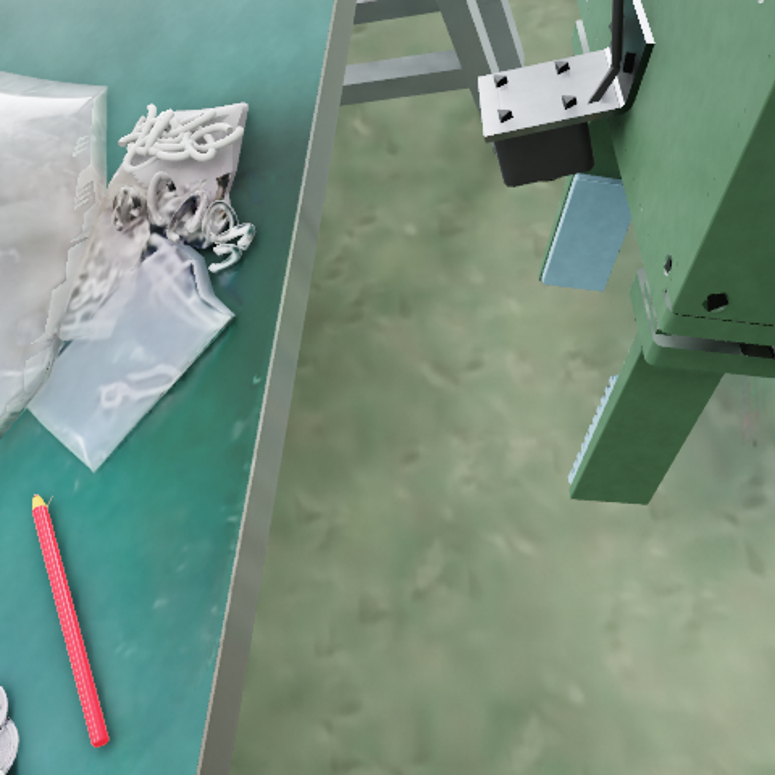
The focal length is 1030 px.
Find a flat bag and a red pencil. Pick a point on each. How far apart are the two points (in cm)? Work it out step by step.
Flat bag: at (159, 344), depth ~ 63.2 cm
Red pencil: at (76, 653), depth ~ 54.7 cm
Gap across the image ~ 16.7 cm
Depth gap = 63.2 - 54.7 = 8.5 cm
Total distance = sqrt(gap across the image**2 + depth gap**2) = sqrt(16.7**2 + 8.5**2) = 18.7 cm
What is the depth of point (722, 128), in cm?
19.3
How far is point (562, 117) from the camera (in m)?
0.249
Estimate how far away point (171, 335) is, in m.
0.632
